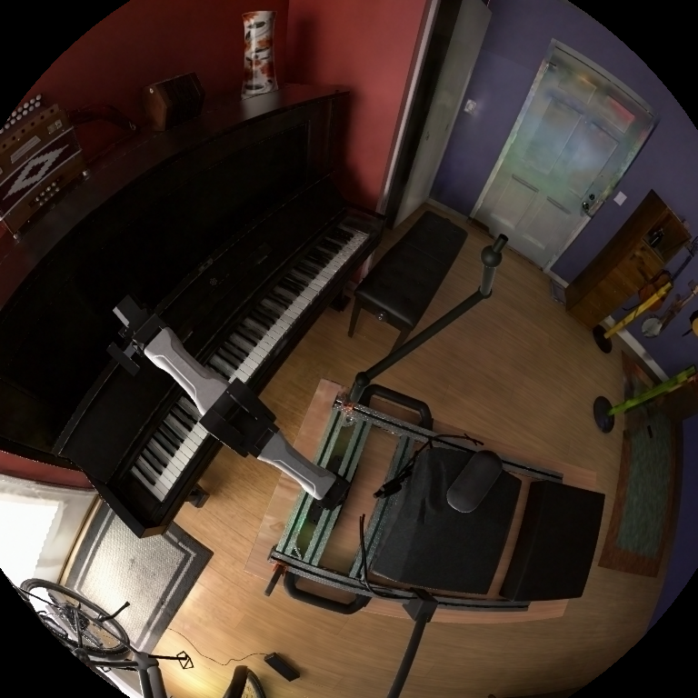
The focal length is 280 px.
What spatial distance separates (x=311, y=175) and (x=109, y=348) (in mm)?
972

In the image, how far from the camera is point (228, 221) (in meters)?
0.785

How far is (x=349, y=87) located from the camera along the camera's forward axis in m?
0.841

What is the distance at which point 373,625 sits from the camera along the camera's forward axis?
100.5cm

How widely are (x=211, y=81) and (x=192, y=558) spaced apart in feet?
7.137

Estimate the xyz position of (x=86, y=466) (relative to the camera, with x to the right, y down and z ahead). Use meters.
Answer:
(-0.719, 0.323, 0.492)

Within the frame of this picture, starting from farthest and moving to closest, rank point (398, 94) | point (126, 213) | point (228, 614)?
point (228, 614) → point (398, 94) → point (126, 213)

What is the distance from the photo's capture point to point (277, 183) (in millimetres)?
881

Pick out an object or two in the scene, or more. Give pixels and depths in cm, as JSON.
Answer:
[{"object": "tall patterned vessel", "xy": [261, 80], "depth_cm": 64.4}, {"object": "piano bench", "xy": [442, 242], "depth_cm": 159.3}, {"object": "black rectangular box", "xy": [541, 571], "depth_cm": 52.6}]

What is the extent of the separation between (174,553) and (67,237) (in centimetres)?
155.8

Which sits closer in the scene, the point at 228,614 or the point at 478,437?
the point at 478,437

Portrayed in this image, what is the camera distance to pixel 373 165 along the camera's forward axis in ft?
3.716

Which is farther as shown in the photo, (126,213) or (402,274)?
(402,274)

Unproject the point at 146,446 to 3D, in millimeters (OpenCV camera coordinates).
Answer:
(-597, 288, 655)

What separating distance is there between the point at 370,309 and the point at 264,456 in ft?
3.584

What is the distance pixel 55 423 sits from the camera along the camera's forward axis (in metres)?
0.441

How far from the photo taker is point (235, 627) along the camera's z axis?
2.959 ft

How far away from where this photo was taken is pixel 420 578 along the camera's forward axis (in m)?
0.515
